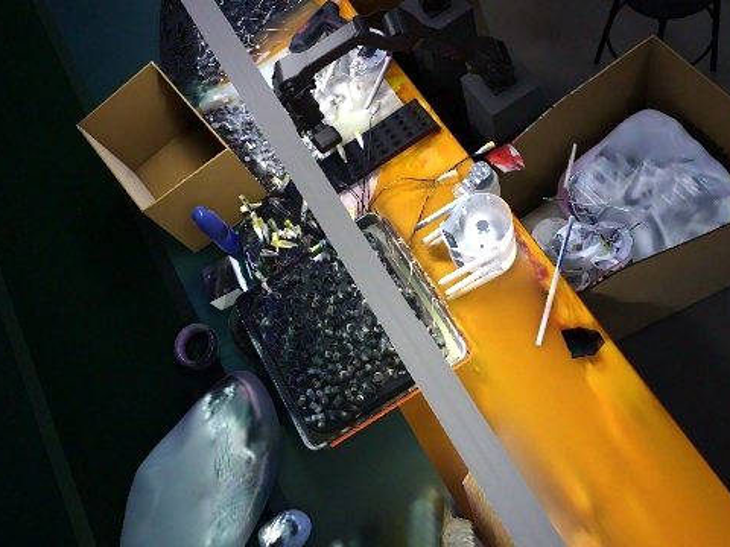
In the real scene, the white round housing at pixel 464,211 and the black tray at pixel 409,122 are separated by 0.36 m, point to point.
The Euclidean distance from point 75,540 to point 181,278 measures 0.65 m.
Measured point to point, point 630,388 and point 219,517 are 0.89 m apart.
A straight line from point 447,20 to point 353,444 would be 1.09 m long.
The distance between the lens and the white round housing at pixel 464,211 is 1.48 m.
